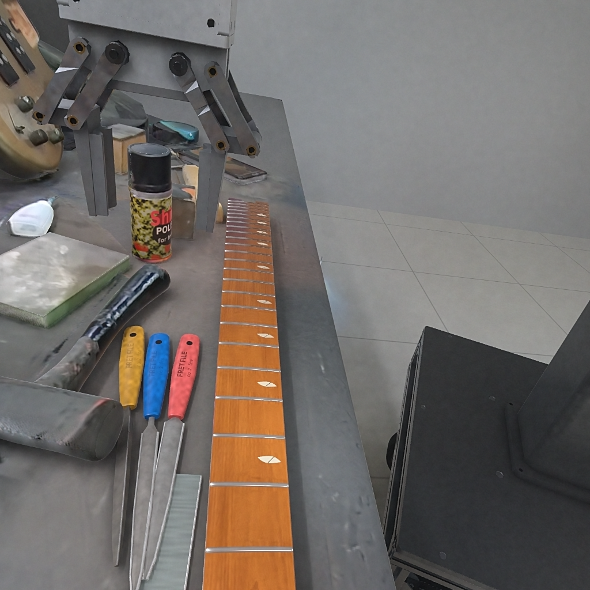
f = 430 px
nearer the camera, the teal tin at (178, 133) or the blue handled file at (157, 347):
the blue handled file
nearer the camera, the spot at (515, 355) or the mallet at (86, 418):
the mallet at (86, 418)
nearer the camera, the spot at (244, 352) or the spot at (168, 191):
the spot at (244, 352)
nearer the camera, the spot at (178, 455) or the spot at (551, 428):
the spot at (178, 455)
nearer the camera, the spot at (567, 389) or the spot at (25, 248):
the spot at (25, 248)
